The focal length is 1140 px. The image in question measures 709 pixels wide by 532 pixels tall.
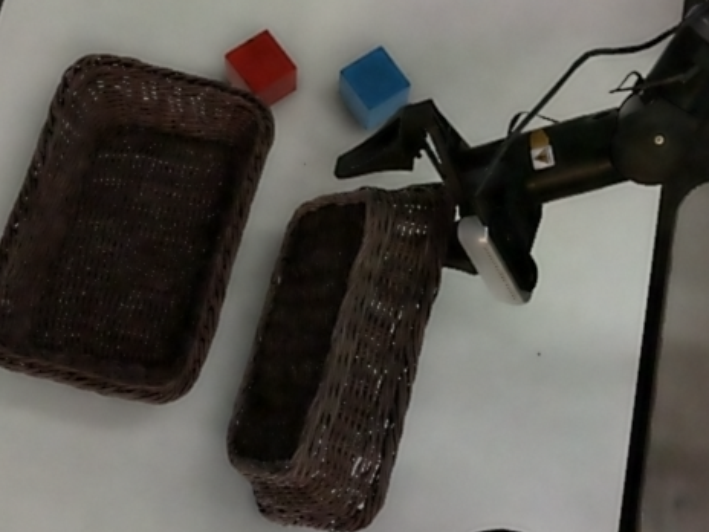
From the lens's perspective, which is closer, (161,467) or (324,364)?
(324,364)

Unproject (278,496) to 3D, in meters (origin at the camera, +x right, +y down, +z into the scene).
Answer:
(-0.060, 0.185, 0.921)

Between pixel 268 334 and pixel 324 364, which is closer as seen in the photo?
pixel 324 364

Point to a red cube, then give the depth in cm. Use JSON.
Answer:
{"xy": [262, 69], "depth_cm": 107.1}

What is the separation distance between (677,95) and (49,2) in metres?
0.648

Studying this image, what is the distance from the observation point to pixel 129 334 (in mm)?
1031

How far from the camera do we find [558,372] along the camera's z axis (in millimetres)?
1057

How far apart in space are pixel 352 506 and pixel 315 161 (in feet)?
1.226

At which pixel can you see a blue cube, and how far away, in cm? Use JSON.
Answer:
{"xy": [378, 83], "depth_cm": 107.3}

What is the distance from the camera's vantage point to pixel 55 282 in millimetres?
1043

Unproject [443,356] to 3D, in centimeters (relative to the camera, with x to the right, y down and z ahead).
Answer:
(8.3, 8.5, 105.5)

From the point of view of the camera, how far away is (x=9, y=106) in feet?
3.609

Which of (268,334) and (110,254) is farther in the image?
(110,254)

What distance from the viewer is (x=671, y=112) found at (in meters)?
0.776

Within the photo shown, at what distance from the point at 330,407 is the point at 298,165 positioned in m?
0.315

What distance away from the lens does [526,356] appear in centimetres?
105.9

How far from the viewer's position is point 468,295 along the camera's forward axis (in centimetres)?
107.3

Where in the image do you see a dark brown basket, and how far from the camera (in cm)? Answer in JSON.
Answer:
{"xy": [266, 442], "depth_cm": 92.7}

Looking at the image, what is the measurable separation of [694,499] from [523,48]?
1.841ft

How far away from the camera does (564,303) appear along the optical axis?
1076mm
